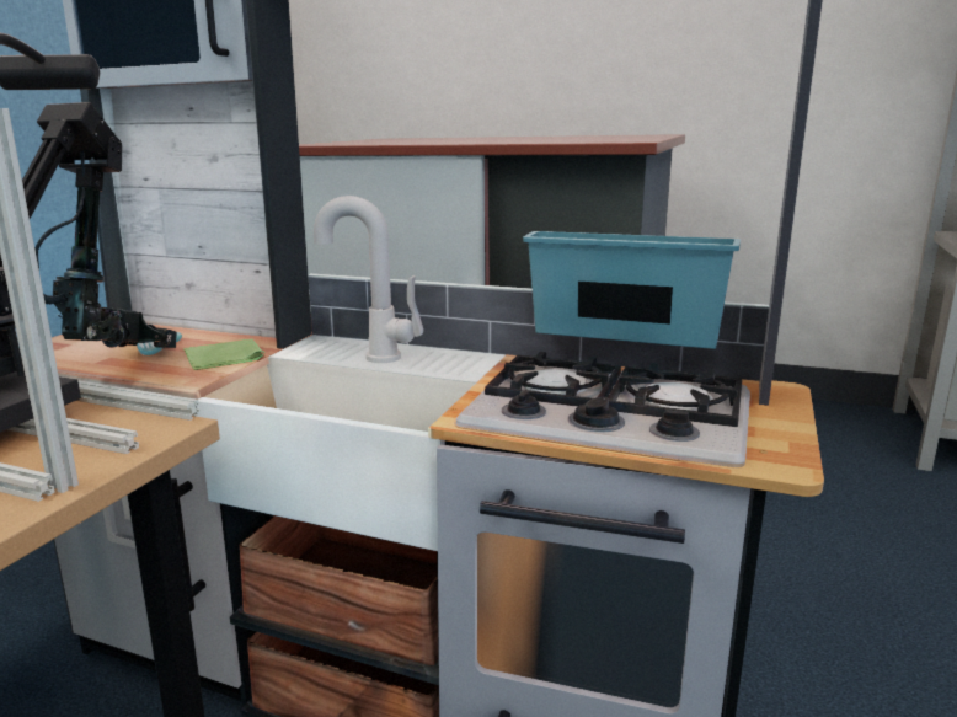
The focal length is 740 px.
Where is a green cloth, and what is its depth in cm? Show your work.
Location: (206, 358)
Edge pixels: (188, 359), (260, 349)
Apparent size = √((260 - 188)² + (359 - 349)²) = 73 px
Real size ≈ 10.6 cm
Distance from the camera = focal length · real size / apparent size = 740 · 10.6 / 73 = 107.5 cm
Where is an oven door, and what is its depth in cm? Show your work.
Location: (584, 592)
Edge pixels: (439, 635), (726, 672)
Apparent size = √((726 - 439)² + (672 - 635)²) = 289 px
Real size ≈ 32.7 cm
Distance from the camera = focal length · real size / apparent size = 740 · 32.7 / 289 = 83.7 cm
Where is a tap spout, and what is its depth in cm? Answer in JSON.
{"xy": [383, 269], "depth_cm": 104.9}
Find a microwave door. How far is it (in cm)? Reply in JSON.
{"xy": [181, 25], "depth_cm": 106.3}
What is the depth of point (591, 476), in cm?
78.6
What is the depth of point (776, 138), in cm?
223.2
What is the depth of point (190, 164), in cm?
118.2
